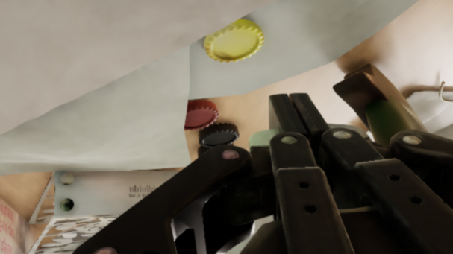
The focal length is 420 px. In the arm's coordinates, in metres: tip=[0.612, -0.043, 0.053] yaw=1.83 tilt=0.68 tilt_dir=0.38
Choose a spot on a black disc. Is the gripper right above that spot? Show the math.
Black disc: at (230, 132)
Where the gripper would land: (254, 2)
Error right in the picture ≈ -0.013 m
Error up in the picture ≈ -0.138 m
Picture right, in the arm's axes = (cos(yaw), sin(yaw)) = (cos(1.83), sin(1.83)) = (-0.256, 0.967)
Picture up, in the arm's axes = (-sin(yaw), cos(yaw)) = (-0.967, -0.256)
Move = error right * picture right + error up * picture up = -0.013 * (-0.256, 0.967) + (-0.138) * (-0.967, -0.256) = (0.137, 0.023) m
New position = tip + move = (0.612, -0.043) + (0.137, 0.023) = (0.749, -0.020) m
Length of the move = sqrt(0.137^2 + 0.023^2) = 0.139 m
Lined up (within 0.02 m)? 0.139 >= 0.02, so no
